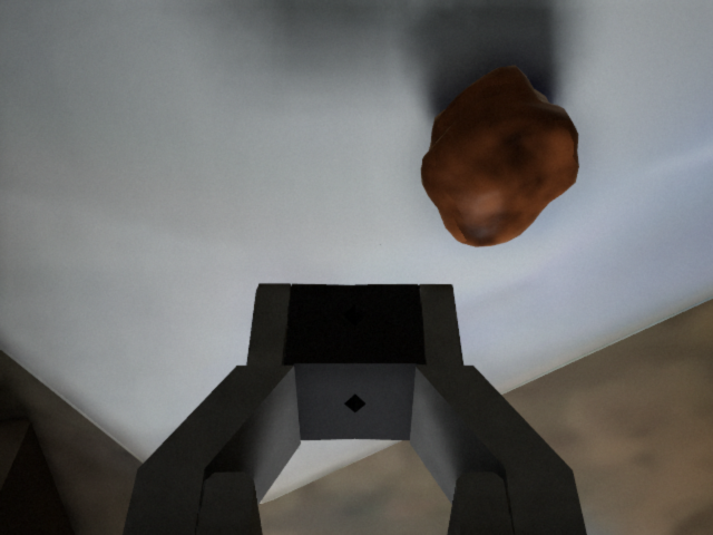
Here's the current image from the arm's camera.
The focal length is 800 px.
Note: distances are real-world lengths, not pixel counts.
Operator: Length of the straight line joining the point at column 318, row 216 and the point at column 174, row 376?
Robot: That's roughly 52 mm.
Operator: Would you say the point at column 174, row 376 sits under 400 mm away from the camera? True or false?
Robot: True
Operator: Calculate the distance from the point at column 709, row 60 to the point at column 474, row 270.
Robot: Around 55 mm, point to point.
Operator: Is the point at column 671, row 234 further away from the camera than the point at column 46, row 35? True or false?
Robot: True
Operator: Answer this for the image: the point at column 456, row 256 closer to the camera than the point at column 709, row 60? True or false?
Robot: False
